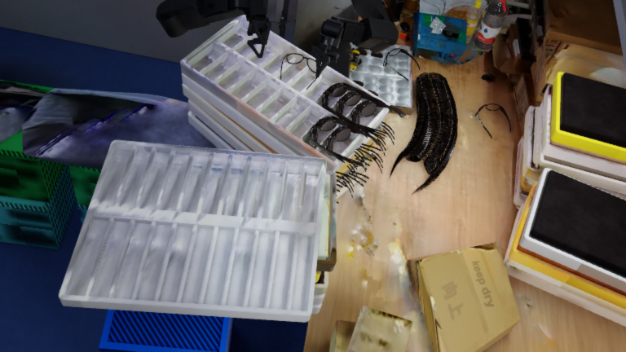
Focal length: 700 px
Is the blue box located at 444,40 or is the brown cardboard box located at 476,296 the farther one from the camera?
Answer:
The blue box
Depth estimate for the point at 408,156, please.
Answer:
9.6 ft
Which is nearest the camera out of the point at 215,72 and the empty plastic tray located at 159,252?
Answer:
The empty plastic tray located at 159,252
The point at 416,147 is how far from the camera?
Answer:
9.6 ft
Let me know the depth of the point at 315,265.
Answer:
6.8 ft
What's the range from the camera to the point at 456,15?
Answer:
11.1 ft
